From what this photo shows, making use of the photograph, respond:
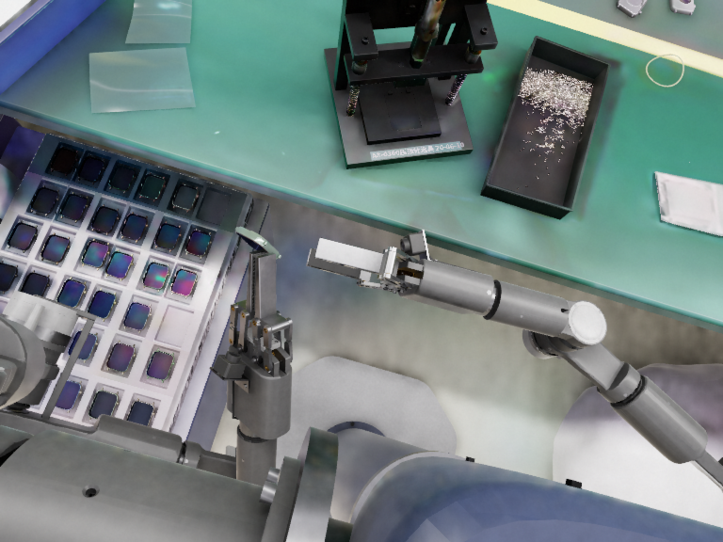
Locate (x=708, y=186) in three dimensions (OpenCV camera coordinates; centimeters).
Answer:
(49.5, -12.0, 75.2)

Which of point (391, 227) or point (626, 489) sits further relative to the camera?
point (626, 489)

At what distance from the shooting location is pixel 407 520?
20.4 cm

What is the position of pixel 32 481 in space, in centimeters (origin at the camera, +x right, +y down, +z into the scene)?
(-14.6, 9.4, 23.5)

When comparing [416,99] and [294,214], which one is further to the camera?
[294,214]

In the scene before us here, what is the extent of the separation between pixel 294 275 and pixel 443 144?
80.4cm

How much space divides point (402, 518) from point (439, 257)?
4.297 ft

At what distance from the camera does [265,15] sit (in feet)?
2.428

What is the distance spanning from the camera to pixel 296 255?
144.3 centimetres

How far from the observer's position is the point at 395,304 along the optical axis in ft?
4.735

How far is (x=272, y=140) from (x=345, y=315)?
2.574 ft

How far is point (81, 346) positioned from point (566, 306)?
572mm

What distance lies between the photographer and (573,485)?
0.244m

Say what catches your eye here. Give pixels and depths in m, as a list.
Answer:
- small white packet (679, 197): 0.741 m
- plastic sheet (142, 86): 0.684 m
- parts tray (215, 209): 1.001 m
- black tray (519, 167): 0.726 m
- black press machine (389, 126): 0.687 m
- watch case (244, 234): 0.548 m

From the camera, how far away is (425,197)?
2.297 ft

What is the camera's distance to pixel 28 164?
102.0 centimetres

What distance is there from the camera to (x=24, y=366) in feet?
1.299

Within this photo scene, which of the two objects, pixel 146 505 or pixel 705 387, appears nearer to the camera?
pixel 146 505
